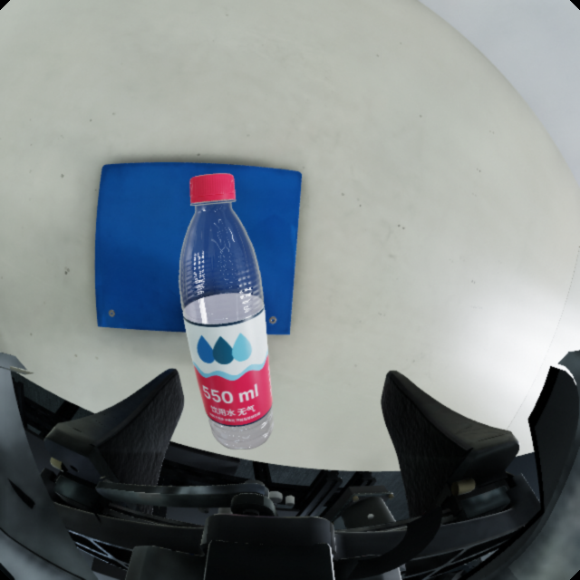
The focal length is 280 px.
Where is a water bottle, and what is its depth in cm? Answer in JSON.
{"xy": [239, 342], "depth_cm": 18.5}
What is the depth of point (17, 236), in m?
0.20
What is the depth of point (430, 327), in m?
0.32
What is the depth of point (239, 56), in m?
0.21
